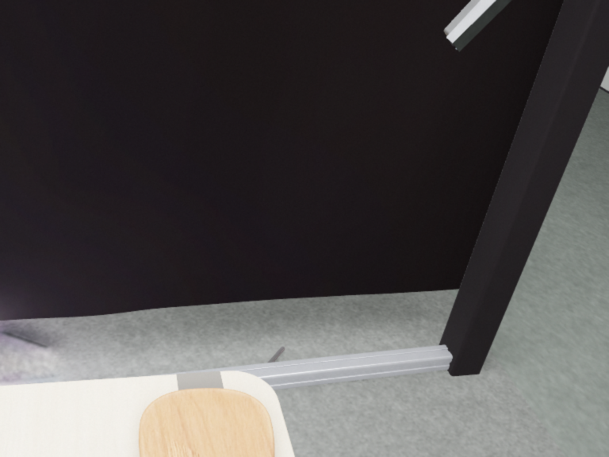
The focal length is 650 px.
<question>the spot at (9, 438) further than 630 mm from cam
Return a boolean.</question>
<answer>False</answer>
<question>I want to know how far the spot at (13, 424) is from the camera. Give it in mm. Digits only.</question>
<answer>350</answer>
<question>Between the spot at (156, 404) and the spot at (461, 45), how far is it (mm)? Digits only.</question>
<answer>252</answer>
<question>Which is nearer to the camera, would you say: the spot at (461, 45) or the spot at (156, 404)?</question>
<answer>spot at (461, 45)</answer>
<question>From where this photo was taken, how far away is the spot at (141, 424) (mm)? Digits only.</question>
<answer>357</answer>
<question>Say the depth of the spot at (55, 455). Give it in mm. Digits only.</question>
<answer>338</answer>
